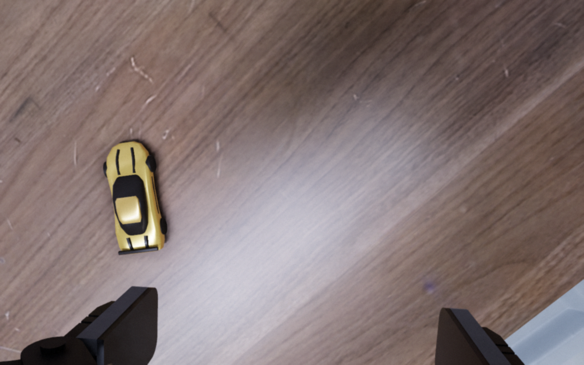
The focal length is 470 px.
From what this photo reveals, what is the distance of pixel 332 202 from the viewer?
0.309 meters

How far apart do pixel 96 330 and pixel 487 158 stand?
257 millimetres

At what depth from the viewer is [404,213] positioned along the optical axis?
306mm

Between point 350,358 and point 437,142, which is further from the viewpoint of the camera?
point 350,358

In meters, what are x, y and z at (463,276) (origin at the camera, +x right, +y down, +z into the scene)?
(0.113, 0.062, 0.309)

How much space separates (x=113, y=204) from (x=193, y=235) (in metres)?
0.055

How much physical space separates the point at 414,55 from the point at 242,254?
17.0cm

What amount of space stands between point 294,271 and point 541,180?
0.552 ft

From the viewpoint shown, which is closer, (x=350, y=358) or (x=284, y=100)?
(x=284, y=100)

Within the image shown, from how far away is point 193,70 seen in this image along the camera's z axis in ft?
0.996

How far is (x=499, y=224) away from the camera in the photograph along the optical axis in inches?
11.93

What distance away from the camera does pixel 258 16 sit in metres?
0.296

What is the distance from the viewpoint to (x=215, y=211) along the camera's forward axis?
315 millimetres

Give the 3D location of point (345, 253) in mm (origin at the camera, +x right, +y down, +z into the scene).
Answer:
(36, 47, 313)

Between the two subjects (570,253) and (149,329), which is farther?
(570,253)

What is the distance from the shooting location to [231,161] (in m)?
0.310

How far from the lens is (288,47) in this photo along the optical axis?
29.7 cm
